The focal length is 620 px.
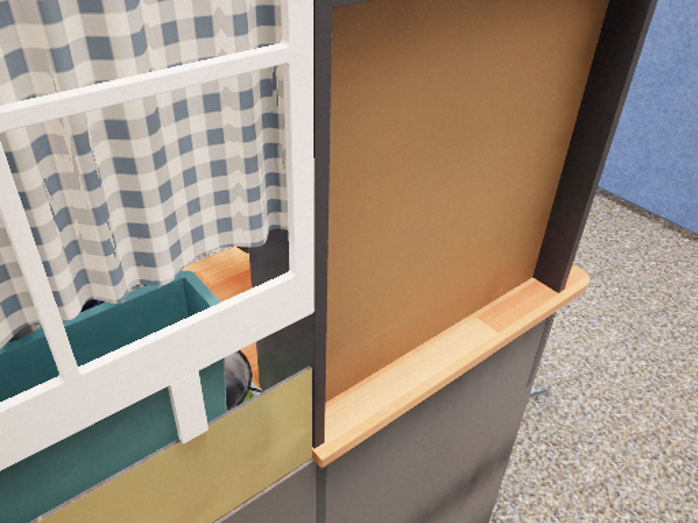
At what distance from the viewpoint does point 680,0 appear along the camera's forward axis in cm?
147.7

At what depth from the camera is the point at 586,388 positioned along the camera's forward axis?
126.1 cm

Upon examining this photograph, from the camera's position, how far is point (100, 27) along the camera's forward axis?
0.25 metres

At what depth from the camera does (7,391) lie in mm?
348

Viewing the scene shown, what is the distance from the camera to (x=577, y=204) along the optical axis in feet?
2.00

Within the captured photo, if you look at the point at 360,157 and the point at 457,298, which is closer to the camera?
the point at 360,157

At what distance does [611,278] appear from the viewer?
1.55 meters

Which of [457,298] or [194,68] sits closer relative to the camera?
[194,68]

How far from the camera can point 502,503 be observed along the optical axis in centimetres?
105.4

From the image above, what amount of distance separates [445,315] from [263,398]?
0.24 meters

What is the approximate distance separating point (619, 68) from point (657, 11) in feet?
4.00

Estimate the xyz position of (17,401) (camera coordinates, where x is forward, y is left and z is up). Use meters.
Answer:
(0.298, 0.159, -0.067)

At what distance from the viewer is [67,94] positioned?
24.2cm

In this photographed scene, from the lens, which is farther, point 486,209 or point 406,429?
point 406,429

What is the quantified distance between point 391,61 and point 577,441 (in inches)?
38.60

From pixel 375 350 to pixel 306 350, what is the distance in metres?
0.12

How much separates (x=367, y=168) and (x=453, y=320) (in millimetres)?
249

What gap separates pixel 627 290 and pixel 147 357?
1415mm

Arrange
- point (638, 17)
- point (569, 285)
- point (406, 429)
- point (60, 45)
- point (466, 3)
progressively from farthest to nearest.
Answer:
1. point (569, 285)
2. point (406, 429)
3. point (638, 17)
4. point (466, 3)
5. point (60, 45)

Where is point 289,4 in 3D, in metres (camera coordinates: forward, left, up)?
(0.283, 0.027, 0.117)

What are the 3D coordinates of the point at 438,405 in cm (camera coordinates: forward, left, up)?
(61.4, -8.8, -14.2)

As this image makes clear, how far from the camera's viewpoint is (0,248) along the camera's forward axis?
0.27m

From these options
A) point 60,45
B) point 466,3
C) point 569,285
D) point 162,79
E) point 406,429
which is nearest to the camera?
point 60,45
